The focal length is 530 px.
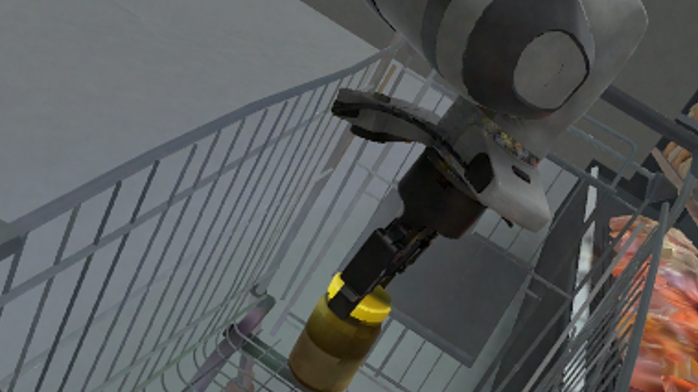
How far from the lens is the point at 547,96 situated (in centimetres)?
34.2

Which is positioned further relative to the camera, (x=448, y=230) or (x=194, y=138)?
(x=448, y=230)

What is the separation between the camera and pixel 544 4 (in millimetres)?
302

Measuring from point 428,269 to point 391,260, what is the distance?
11.37 inches

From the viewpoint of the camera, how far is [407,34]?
37.5 centimetres

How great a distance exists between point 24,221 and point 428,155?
0.273 metres

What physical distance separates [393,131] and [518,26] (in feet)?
0.481

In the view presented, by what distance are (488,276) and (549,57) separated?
0.400m

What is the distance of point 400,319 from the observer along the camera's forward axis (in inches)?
27.26

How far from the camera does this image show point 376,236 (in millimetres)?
423

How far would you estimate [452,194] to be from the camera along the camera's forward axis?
42.6 cm

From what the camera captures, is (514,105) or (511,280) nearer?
(514,105)

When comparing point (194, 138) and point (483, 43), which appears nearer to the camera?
point (483, 43)

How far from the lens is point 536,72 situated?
32.4cm

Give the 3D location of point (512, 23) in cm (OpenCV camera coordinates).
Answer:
(9.5, -9.9, 30.3)

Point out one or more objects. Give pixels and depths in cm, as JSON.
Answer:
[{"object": "metal shopping cart", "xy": [472, 278], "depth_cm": 67.5}, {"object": "jar", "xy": [317, 368], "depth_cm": 50.7}]

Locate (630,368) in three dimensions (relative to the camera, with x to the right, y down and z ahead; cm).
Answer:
(20.5, 12.5, 35.1)

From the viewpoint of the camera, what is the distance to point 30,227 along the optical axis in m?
0.299
